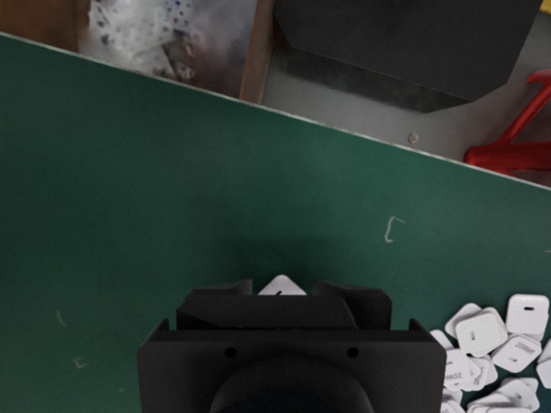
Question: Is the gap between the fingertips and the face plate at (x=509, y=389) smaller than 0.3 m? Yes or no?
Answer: Yes

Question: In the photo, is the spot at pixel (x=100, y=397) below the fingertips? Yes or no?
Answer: Yes

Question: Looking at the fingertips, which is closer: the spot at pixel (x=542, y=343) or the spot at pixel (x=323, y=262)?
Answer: The spot at pixel (x=323, y=262)

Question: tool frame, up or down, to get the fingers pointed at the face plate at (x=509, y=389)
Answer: Down

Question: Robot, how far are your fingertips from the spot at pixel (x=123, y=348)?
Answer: 0.144 m

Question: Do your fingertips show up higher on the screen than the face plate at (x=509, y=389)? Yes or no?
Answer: Yes

